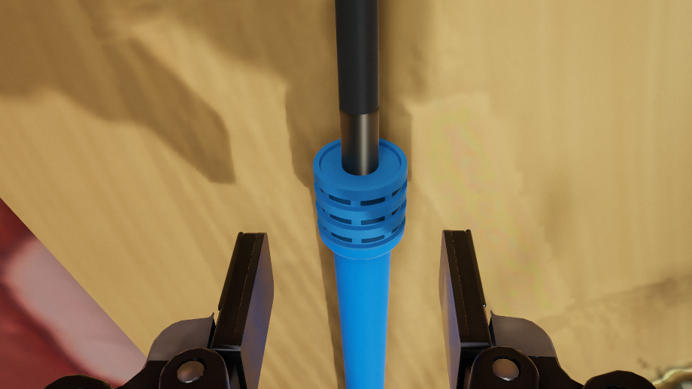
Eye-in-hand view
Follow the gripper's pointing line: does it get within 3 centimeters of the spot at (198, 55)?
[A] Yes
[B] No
[B] No
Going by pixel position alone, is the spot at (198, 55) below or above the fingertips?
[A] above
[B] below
[A] above
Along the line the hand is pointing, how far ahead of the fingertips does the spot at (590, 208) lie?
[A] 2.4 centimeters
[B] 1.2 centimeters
[A] 2.4 centimeters
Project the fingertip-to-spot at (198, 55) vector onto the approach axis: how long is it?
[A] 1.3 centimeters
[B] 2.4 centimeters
[B] 2.4 centimeters
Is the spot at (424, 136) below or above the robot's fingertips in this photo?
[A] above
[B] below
[A] above
